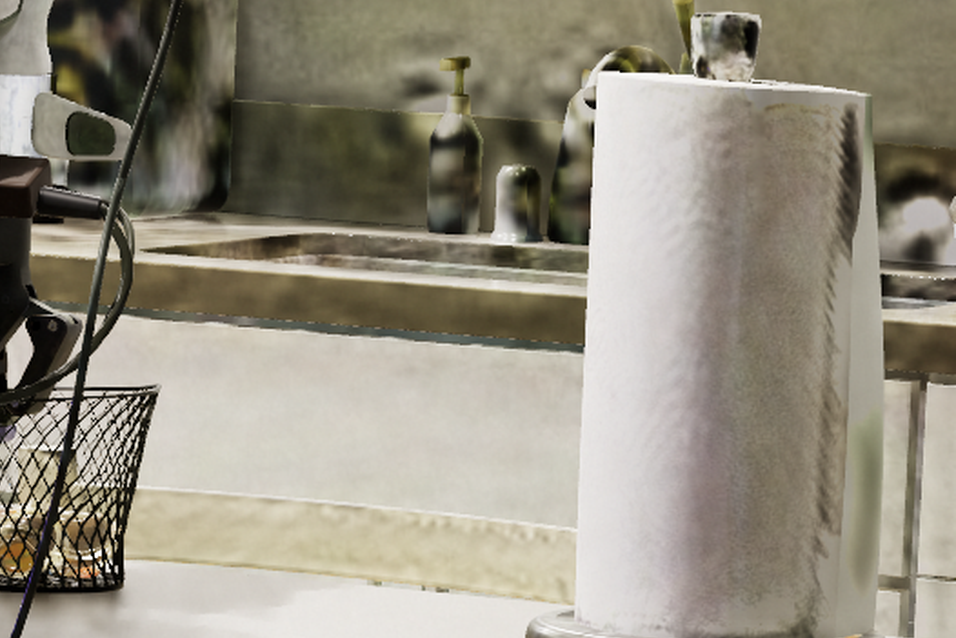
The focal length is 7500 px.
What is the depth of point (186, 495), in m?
4.466
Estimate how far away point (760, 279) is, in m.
3.760
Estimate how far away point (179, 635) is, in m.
3.930
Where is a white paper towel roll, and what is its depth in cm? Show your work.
Pixel: (760, 551)
Edges: (585, 353), (883, 366)
Apparent size = √((883 − 585)² + (366 − 353)²) = 298 px
True size ≈ 15.2 cm
Distance from the camera = focal length × true size / apparent size = 7500 × 15.2 / 298 = 382.6 cm
